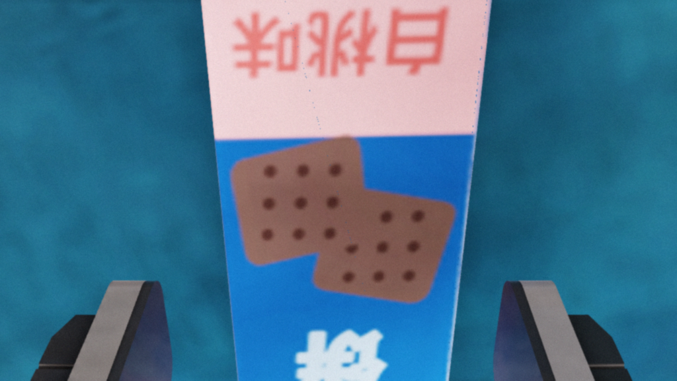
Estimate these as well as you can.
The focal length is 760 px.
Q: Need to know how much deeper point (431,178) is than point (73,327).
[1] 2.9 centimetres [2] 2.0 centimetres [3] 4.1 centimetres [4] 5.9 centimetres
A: [3]
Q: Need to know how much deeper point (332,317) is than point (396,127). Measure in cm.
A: 2.5 centimetres.
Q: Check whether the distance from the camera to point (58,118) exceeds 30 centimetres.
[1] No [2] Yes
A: [1]
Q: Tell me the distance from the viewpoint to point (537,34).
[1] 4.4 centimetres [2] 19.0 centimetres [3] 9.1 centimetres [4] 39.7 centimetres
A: [2]
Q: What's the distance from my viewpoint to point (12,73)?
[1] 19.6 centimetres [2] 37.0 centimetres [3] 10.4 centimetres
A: [1]
